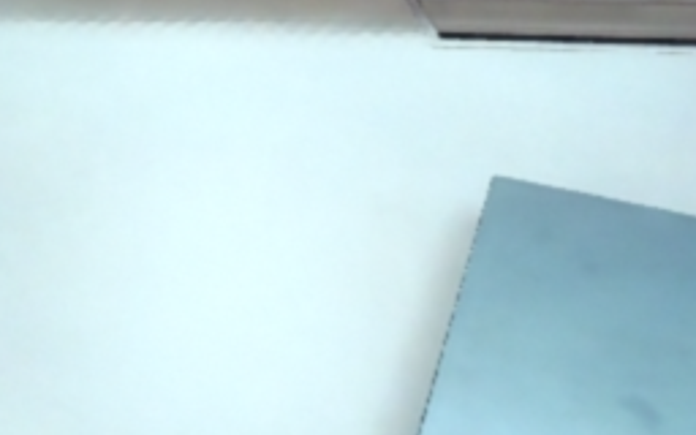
- How far is the point at (691, 205) from where the picture was taken?
1) 97.8 cm 2) 46.0 cm
- 2
- how far away is the point at (691, 224) from the point at (691, 205)
1) 6.6 cm 2) 2.1 cm 3) 3.1 cm 4) 4.5 cm
- 1
- More than 30 cm between the camera and the point at (539, 96)?
1) No 2) Yes
- 2
- How far into the scene is the point at (327, 91), counting from the camera?
1) 112.1 cm 2) 233.2 cm 3) 25.9 cm 4) 53.9 cm
- 4
